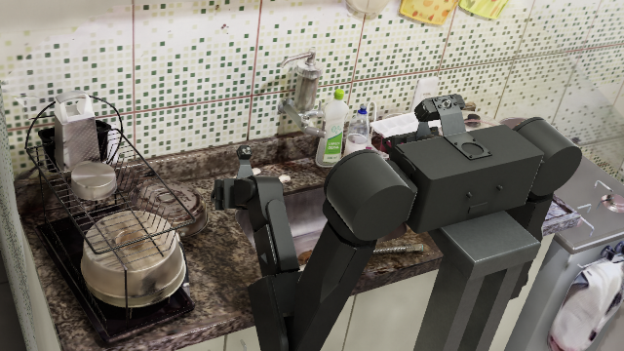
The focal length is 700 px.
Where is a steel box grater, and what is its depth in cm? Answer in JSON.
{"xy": [68, 133], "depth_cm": 145.0}
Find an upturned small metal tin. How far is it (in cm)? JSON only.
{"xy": [99, 180], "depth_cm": 146.5}
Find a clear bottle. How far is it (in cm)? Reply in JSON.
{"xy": [357, 140], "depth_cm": 191.4}
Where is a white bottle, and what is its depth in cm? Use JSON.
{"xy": [331, 110], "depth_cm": 190.4}
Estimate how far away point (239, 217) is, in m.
1.851
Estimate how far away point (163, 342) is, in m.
1.416
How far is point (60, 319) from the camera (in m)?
1.434
